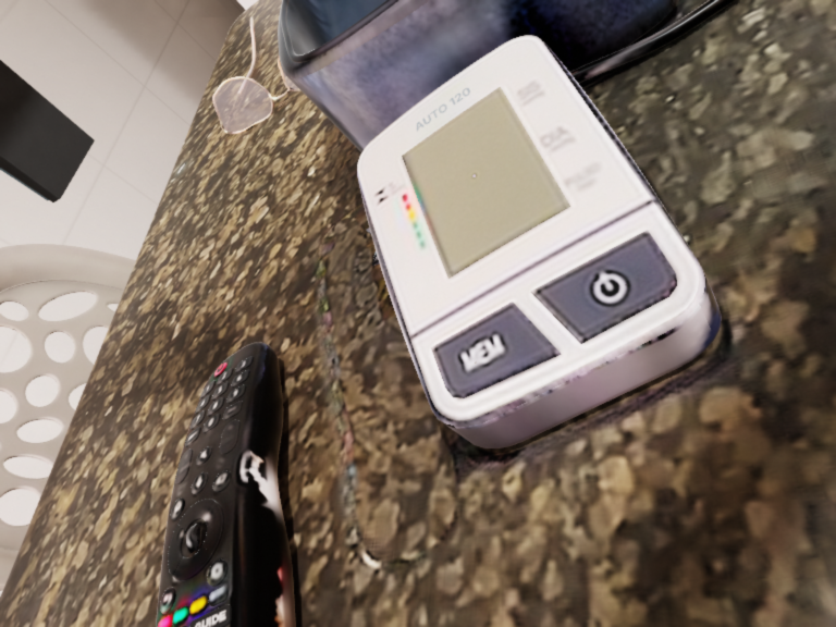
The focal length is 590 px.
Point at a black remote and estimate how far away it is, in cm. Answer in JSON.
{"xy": [242, 408], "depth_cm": 24.4}
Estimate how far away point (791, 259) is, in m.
0.17
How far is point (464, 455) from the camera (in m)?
0.20
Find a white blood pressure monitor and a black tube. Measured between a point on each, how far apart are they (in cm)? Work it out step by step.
White blood pressure monitor: at (462, 218), depth ≈ 20.3 cm
Black tube: at (617, 57), depth ≈ 25.5 cm
Difference in the image plane ≈ 10.6 cm
Depth difference = 25.5 − 20.3 = 5.2 cm
Straight-line distance = √(difference in the image plane² + depth difference²) = √(10.6² + 5.2²) = 11.8 cm
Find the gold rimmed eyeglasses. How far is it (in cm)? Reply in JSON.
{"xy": [238, 93], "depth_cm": 46.6}
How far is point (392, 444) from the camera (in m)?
0.23
